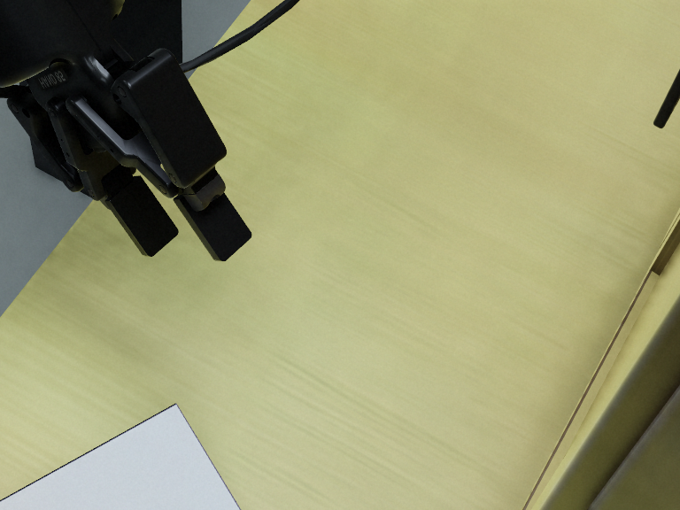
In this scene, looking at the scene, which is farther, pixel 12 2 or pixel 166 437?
pixel 166 437

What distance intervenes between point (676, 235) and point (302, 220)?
0.259 m

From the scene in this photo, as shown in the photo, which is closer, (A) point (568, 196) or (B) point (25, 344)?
(B) point (25, 344)

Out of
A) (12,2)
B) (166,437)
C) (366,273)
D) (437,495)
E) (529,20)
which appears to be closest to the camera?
(12,2)

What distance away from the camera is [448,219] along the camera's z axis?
0.925 meters

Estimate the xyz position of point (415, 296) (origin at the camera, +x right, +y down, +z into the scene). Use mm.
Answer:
(47, 26, 897)

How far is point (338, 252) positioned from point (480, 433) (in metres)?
0.145

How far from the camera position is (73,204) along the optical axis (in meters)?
1.749

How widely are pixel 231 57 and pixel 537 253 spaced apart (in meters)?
0.243

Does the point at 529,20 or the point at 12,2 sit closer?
the point at 12,2

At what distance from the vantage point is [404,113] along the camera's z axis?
96.0 cm

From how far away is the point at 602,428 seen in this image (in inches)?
16.13

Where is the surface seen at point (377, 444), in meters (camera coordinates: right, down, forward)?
(0.022, 0.111, 0.849)

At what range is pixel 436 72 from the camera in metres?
0.978

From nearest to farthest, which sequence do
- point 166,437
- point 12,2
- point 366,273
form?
1. point 12,2
2. point 166,437
3. point 366,273

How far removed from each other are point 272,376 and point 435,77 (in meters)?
0.246

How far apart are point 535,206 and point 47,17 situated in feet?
1.299

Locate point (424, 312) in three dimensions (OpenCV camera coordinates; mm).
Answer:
(52, 35, 893)

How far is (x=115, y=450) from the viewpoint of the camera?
0.757m

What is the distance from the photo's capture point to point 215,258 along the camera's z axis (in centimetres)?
69.0

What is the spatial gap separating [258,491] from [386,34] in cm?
33.7

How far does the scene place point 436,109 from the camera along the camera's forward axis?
96.4 centimetres

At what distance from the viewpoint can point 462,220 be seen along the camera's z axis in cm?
92.5
